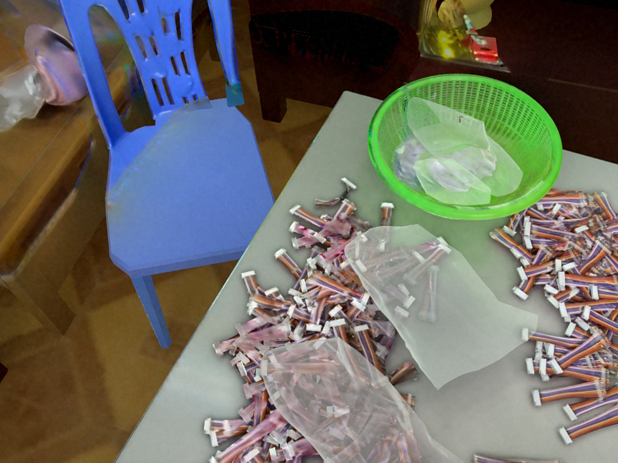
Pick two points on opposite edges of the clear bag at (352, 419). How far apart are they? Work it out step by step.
True span ≈ 12.8 cm
Endpoints: (318, 452), (390, 383)
Apparent span = √((390 − 318)² + (452 − 383)²) = 100 px
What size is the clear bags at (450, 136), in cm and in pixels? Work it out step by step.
True span ≈ 23.5 cm
Endpoints: (407, 112), (521, 178)
Apparent span = √((521 − 407)² + (178 − 112)²) = 132 px
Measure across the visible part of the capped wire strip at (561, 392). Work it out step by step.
True span ≈ 10.2 cm
Endpoints: (532, 396), (605, 388)
Apparent span = √((605 − 532)² + (396 − 388)²) = 73 px
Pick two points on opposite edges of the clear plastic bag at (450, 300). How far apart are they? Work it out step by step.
True span ≈ 25.7 cm
Endpoints: (399, 226), (493, 362)
Apparent span = √((493 − 399)² + (362 − 226)²) = 165 px
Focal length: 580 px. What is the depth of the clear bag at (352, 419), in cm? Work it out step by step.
Distance = focal length × true span ÷ apparent span = 580 × 12.8 ÷ 100 = 74.2 cm
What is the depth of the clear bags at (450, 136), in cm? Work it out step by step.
Distance = focal length × true span ÷ apparent span = 580 × 23.5 ÷ 132 = 103.3 cm
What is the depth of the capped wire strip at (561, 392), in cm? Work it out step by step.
Distance = focal length × true span ÷ apparent span = 580 × 10.2 ÷ 73 = 81.0 cm
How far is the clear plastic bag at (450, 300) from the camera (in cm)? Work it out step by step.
Distance = focal length × true span ÷ apparent span = 580 × 25.7 ÷ 165 = 90.3 cm
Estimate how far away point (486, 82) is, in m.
1.040
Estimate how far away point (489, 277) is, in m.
0.924
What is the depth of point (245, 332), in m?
0.859
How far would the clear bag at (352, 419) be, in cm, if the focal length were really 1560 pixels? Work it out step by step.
Distance = focal length × true span ÷ apparent span = 1560 × 12.8 ÷ 100 = 199.7 cm
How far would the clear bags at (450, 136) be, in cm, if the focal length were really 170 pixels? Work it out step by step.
Distance = focal length × true span ÷ apparent span = 170 × 23.5 ÷ 132 = 30.3 cm
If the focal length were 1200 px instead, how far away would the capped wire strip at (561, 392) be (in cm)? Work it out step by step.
Distance = focal length × true span ÷ apparent span = 1200 × 10.2 ÷ 73 = 167.7 cm
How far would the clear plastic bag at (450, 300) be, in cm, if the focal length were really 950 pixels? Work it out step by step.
Distance = focal length × true span ÷ apparent span = 950 × 25.7 ÷ 165 = 148.0 cm
